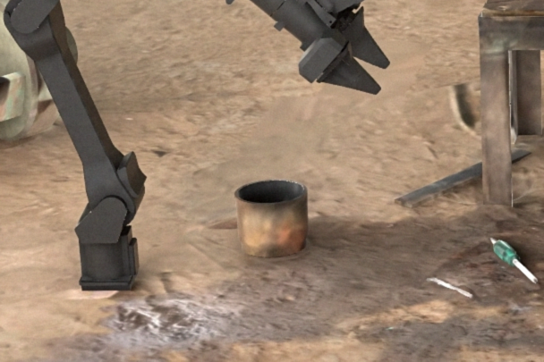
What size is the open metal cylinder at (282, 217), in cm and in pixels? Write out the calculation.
True span ≈ 9.0 cm
Endpoints: (237, 219), (307, 217)
Apparent span = sqrt((307 - 237)^2 + (219 - 217)^2) = 70 px
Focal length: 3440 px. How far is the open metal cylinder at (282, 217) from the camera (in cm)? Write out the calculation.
Distance = focal length * true span / apparent span = 3440 * 9.0 / 70 = 442.3 cm
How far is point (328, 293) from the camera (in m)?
4.260
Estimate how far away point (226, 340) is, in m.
4.129
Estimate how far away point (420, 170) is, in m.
4.648
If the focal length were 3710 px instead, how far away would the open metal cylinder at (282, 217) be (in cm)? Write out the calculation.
Distance = focal length * true span / apparent span = 3710 * 9.0 / 70 = 477.0 cm
